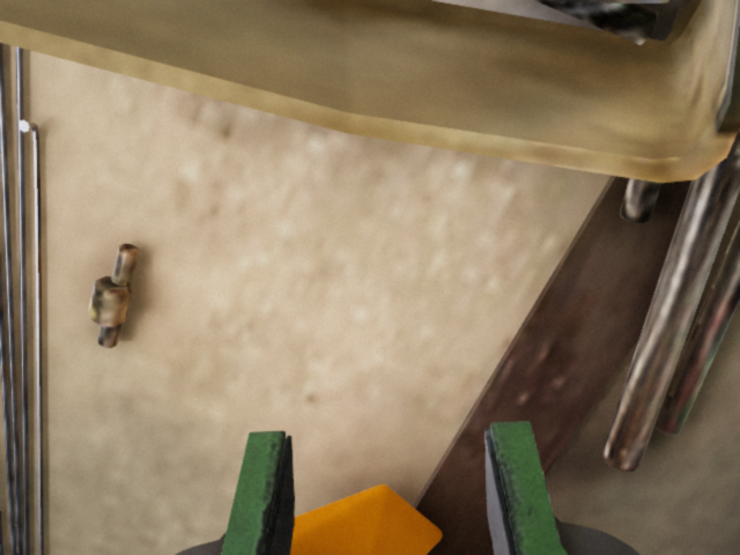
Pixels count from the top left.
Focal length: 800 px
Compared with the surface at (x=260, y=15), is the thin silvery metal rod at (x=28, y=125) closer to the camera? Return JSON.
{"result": false}

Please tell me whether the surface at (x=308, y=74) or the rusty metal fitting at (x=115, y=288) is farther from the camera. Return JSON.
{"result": "rusty metal fitting at (x=115, y=288)"}

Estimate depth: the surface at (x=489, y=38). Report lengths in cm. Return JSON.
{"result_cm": 22.3}

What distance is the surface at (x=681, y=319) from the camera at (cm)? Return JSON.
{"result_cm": 26.1}

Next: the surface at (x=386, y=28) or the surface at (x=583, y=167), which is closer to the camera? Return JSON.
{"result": "surface at (x=583, y=167)"}

